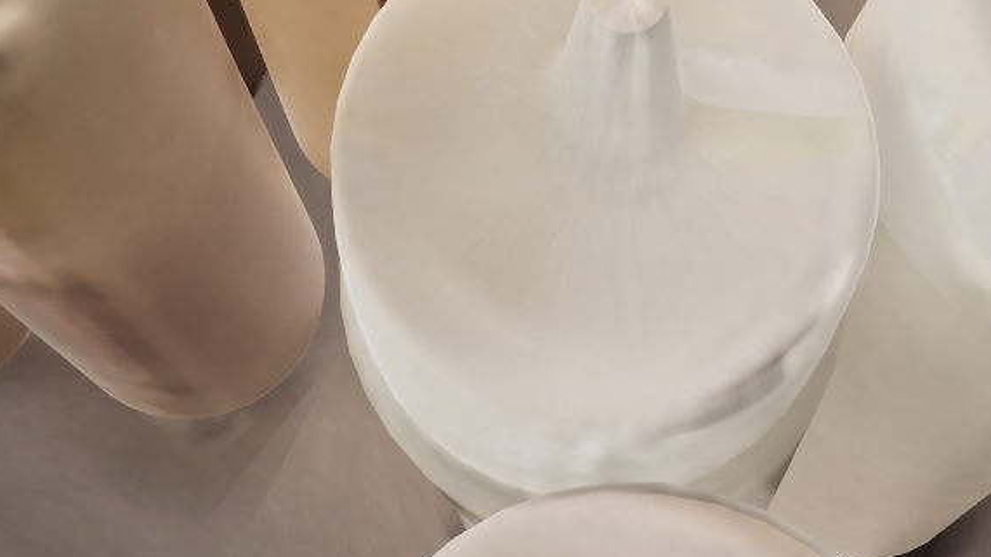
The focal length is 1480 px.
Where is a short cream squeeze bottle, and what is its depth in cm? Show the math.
Pixel: (662, 276)
Edges: (335, 230), (879, 192)
Span in pixels = √((879 - 335)² + (230 - 192)²) = 545 px
Physical span ≈ 4.4 cm
Distance = focal length × physical span / span in pixels = 1480 × 4.4 / 545 = 11.9 cm
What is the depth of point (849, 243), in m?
0.119
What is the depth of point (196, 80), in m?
0.187
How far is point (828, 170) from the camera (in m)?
0.120
